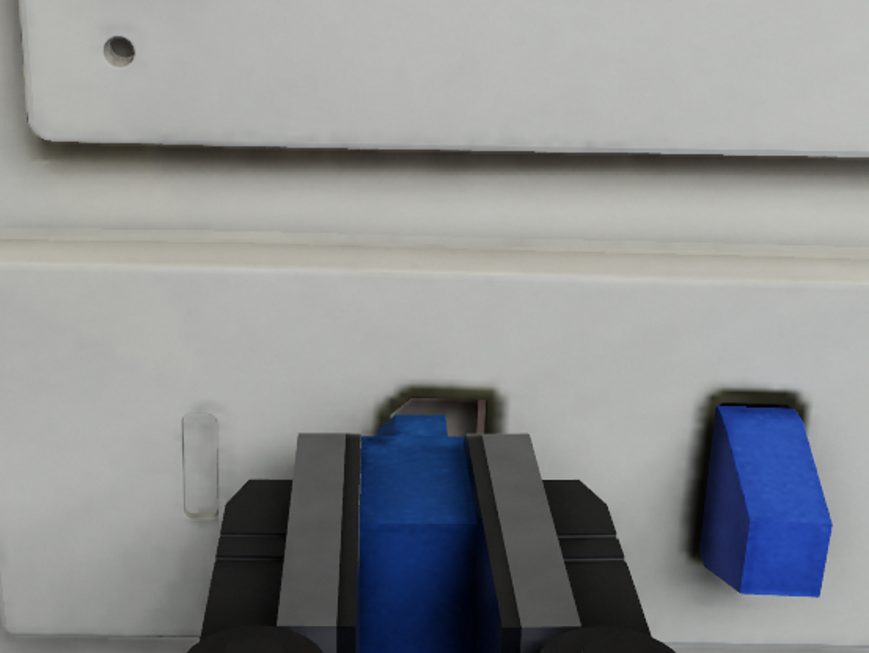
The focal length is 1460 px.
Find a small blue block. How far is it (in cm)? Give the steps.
Position in the image: (791, 524)
Edge pixels: (759, 594), (780, 407)
Span in pixels = sqrt((780 - 759)**2 + (594 - 407)**2) = 188 px
Physical span ~ 2.2 cm
Depth = focal length * physical span / span in pixels = 1460 * 2.2 / 188 = 17.1 cm
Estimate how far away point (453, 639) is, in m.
0.147
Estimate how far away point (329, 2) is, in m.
0.154
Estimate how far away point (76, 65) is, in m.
0.156
